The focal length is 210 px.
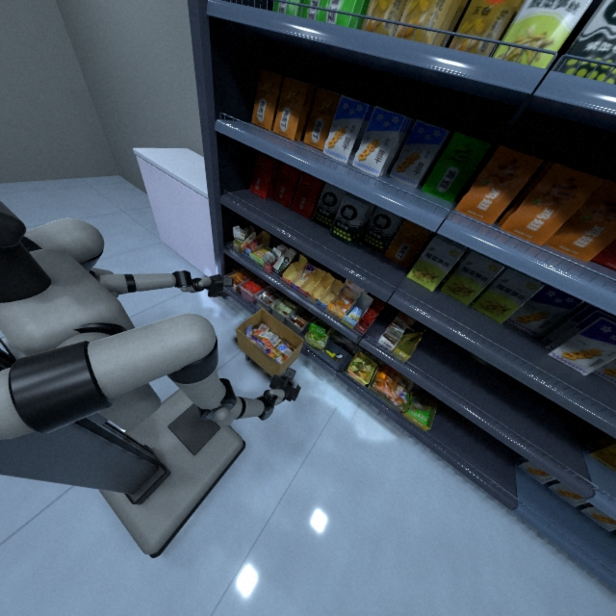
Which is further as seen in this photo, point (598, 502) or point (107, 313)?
point (598, 502)

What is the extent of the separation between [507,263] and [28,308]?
3.660ft

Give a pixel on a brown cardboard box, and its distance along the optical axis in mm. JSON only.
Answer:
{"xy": [251, 349], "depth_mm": 1322}

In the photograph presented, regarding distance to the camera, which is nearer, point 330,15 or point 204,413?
point 204,413

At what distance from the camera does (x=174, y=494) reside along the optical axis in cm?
87.6

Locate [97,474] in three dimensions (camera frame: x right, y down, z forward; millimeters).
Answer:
(-559, 441, 558)

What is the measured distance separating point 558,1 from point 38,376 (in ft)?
4.456

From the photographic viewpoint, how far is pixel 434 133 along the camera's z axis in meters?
0.907

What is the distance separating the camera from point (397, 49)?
1.964 ft

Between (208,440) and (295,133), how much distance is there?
1651 mm

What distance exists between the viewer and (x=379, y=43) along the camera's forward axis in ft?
2.011

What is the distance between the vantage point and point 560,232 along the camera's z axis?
782 millimetres

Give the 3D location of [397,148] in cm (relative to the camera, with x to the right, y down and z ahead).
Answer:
(44.0, -77.9, 102.6)

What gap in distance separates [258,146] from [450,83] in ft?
2.605

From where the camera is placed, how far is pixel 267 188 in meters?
1.388

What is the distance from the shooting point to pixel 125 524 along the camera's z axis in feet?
2.633

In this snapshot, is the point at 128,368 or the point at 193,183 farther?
the point at 193,183

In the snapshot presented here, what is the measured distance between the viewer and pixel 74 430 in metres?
0.426
